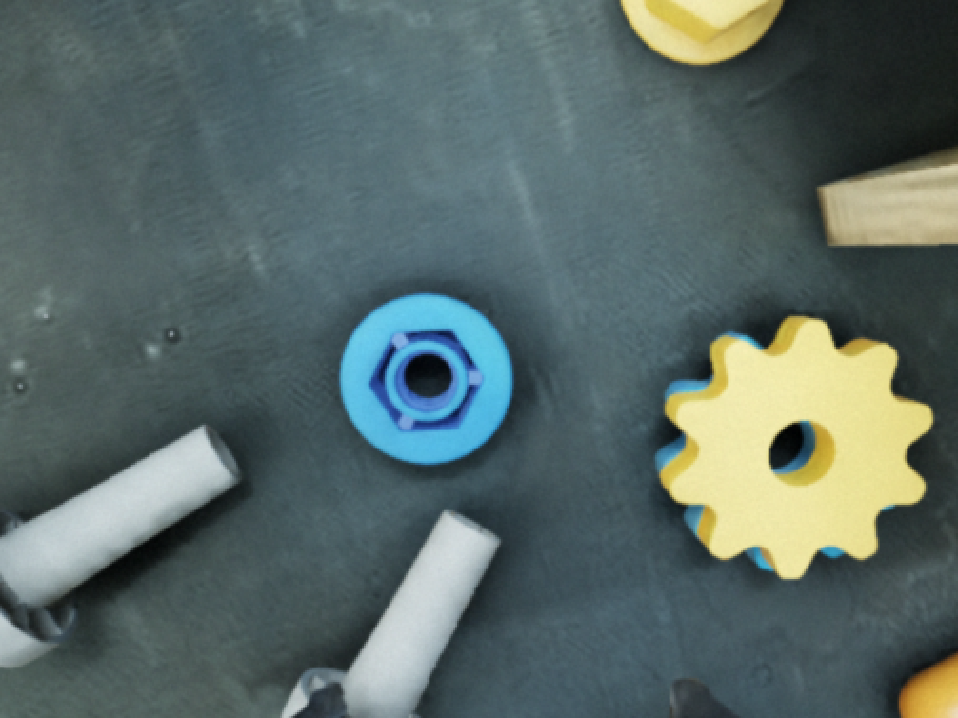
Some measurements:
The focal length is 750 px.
Question: What lateral offset do the fingertips have to make up to be aligned with the light grey cylinder at 18,576 in m?
Answer: 0.093 metres to the left

Question: How far ahead of your fingertips is the yellow gear at 779,507, counting only the way the gripper faces in m?
Answer: 0.045 metres

Question: What lateral correction lines the TCP up with the blue round nut at 469,397 in m?
Answer: 0.007 metres to the left

Question: Distance from the end of the fingers to the yellow round nut at 701,31, please. [m]
Answer: 0.125 metres

Question: What's the horizontal offset of the yellow gear at 779,507 from the tool tip in this view in m?
Answer: 0.056 metres to the right

Question: teleop check: sideways distance from claw to the spot at 248,54 in m?
Answer: 0.051 metres to the left

Question: From the fingertips, how far forward (along the gripper axis) is the blue round nut at 469,397 in m?
Answer: 0.063 metres

Question: How far forward along the gripper's axis does the light grey cylinder at 18,576 sit relative to the gripper's fingertips in m?
Answer: 0.031 metres

